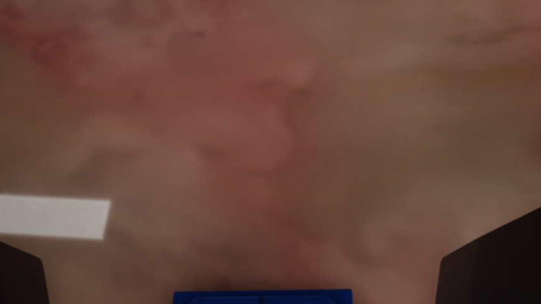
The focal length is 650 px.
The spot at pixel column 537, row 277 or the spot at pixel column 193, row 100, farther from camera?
spot at pixel column 193, row 100

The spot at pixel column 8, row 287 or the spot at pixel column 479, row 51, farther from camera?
spot at pixel column 479, row 51

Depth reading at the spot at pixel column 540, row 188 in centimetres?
14.6

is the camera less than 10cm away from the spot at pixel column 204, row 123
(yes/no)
no

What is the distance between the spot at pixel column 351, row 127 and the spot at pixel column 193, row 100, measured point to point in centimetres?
3.9

